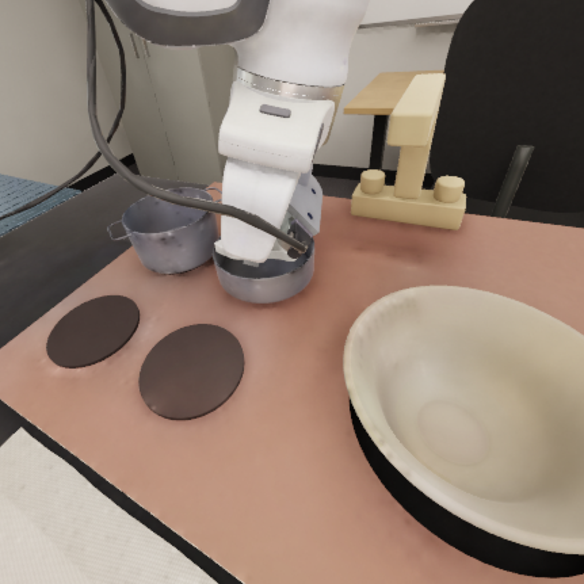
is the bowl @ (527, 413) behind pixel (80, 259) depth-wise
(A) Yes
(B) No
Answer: (B)
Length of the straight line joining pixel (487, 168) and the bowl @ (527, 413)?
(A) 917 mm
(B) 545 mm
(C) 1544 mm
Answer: (A)
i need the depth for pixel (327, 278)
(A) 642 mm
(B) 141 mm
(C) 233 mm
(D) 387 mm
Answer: (D)
